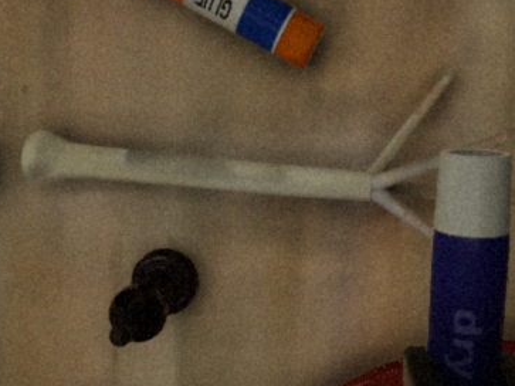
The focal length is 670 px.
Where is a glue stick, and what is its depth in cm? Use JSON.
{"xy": [214, 2], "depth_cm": 25.5}
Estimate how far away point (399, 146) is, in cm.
25.7
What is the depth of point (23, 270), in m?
0.297
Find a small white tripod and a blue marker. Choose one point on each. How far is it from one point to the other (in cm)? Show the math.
Small white tripod: at (43, 161), depth ≈ 26.6 cm
Blue marker: at (464, 189), depth ≈ 14.1 cm
Difference across the image ≈ 13.9 cm
Depth difference = 26.6 - 14.1 = 12.5 cm
Total distance = √(difference across the image² + depth difference²) = √(13.9² + 12.5²) = 18.7 cm
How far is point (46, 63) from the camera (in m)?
0.280
